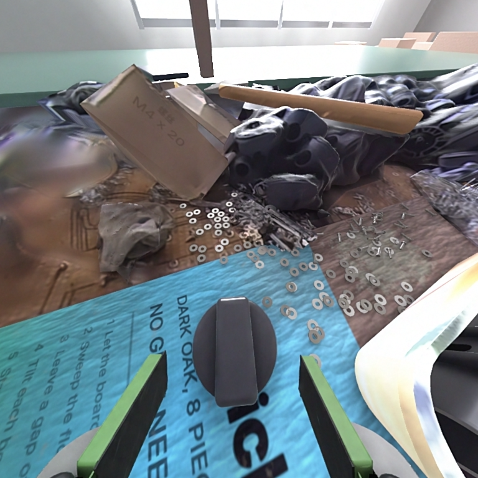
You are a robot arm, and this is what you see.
**Question:** sideways + vertical offset from gripper axis to the point at (223, 137)
Use a full sentence.
**Answer:** You point straight at the point at (223, 137) after moving 2.2 centimetres left and 22.9 centimetres up.

**Question:** Looking at this frame, should the TCP go left to align with the grey rag seen at (133, 225)? True or false?
**Answer:** true

**Question:** Next target the point at (178, 114): what gripper-frame move gets the fingertips there? Use a full sentence.
**Answer:** To touch the point at (178, 114), the robot must shift its gripper 8.7 centimetres left, 24.9 centimetres up and 14.5 centimetres forward.

